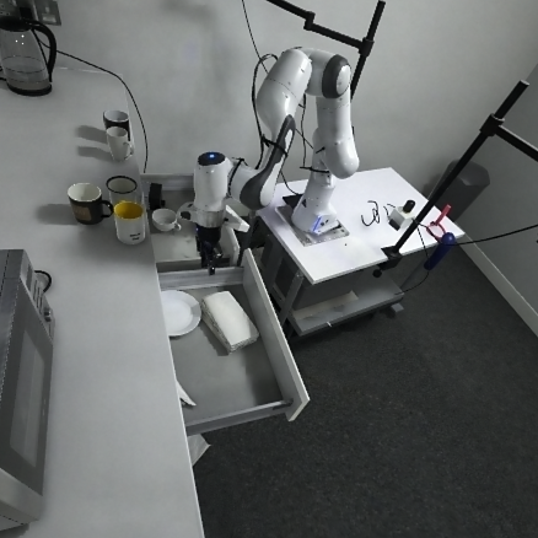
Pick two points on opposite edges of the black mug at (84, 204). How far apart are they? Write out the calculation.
Physical size ≈ 10.3 cm
Edges: (72, 212), (101, 194)
Apparent size = √((101 - 72)² + (212 - 194)²) = 34 px
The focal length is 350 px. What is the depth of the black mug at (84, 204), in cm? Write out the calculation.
Depth = focal length × physical size / apparent size = 350 × 10.3 / 34 = 106.0 cm
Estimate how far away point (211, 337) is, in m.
1.16
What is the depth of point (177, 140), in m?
2.09
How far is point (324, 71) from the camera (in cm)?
93.5
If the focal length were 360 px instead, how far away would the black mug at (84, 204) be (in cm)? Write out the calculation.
Depth = focal length × physical size / apparent size = 360 × 10.3 / 34 = 109.1 cm
